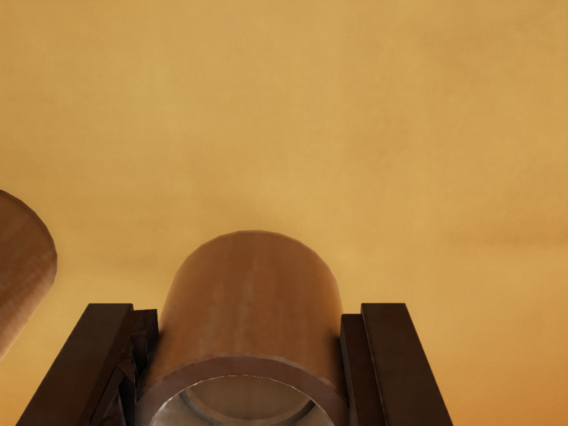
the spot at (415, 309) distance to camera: 0.14m.
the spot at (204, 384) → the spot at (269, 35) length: 0.06m.
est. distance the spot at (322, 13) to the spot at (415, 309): 0.07m.
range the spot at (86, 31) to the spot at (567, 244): 0.11m.
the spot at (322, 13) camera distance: 0.11m.
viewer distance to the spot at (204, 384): 0.11m.
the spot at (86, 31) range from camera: 0.11m.
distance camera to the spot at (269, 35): 0.11m.
